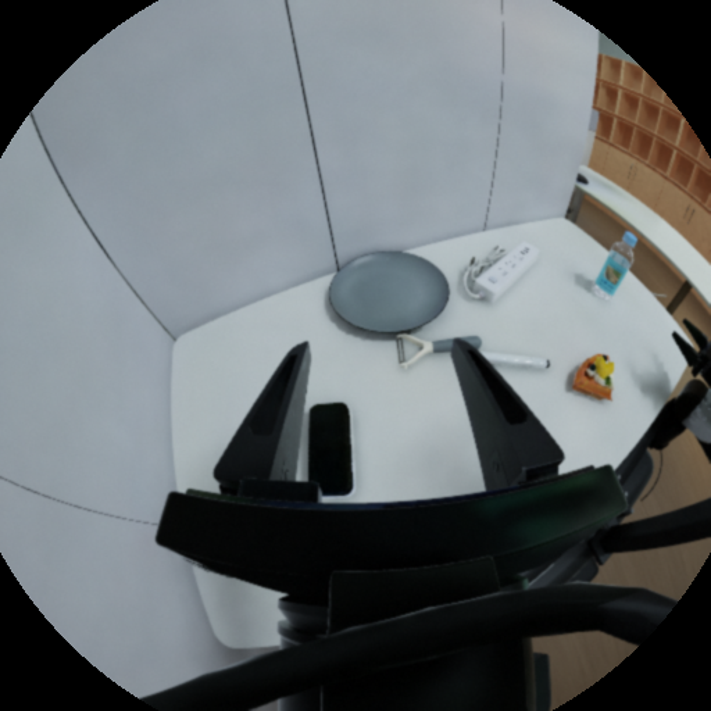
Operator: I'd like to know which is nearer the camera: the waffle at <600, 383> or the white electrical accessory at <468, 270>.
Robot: The waffle.
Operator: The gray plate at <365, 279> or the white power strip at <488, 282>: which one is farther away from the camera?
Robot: The gray plate.
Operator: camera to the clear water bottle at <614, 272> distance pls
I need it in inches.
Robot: 15.8 inches.
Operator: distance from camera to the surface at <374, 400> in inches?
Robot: 16.0 inches.
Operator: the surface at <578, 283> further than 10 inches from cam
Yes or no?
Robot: Yes.
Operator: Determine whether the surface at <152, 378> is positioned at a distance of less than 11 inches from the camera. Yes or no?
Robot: No.
